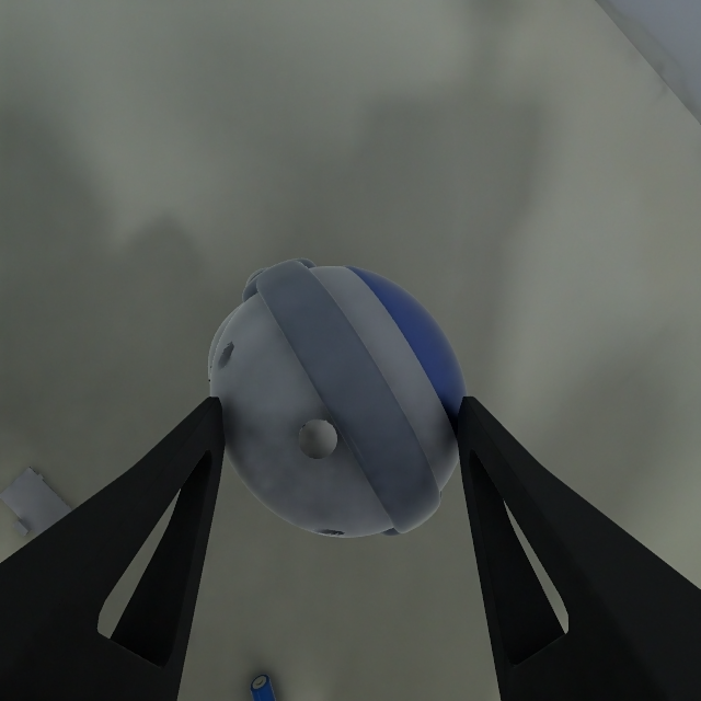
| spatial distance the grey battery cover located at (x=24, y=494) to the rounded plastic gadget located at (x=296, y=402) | 11.8 inches |
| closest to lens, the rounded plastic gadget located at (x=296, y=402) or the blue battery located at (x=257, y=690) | The rounded plastic gadget |
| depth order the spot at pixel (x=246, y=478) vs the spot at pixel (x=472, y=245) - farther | The spot at pixel (x=472, y=245) |
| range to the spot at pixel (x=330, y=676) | 11.5 inches |
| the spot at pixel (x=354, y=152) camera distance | 11.2 inches |
